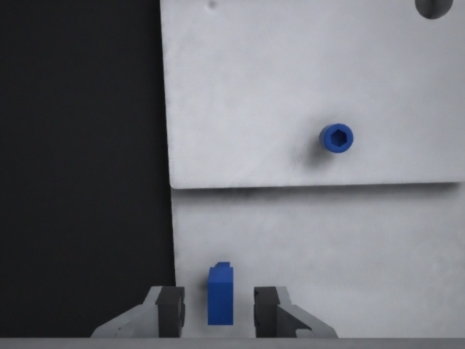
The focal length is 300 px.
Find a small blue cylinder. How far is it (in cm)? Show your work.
Position in the image: (330, 141)
Endpoints: (319, 138), (353, 138)
Apparent size = 353 − 319 = 34 px
True size ≈ 1.4 cm
Depth = focal length × true size / apparent size = 300 × 1.4 / 34 = 12.4 cm
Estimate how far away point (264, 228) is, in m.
0.162
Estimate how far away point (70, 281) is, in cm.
17.3
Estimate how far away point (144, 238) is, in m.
0.169
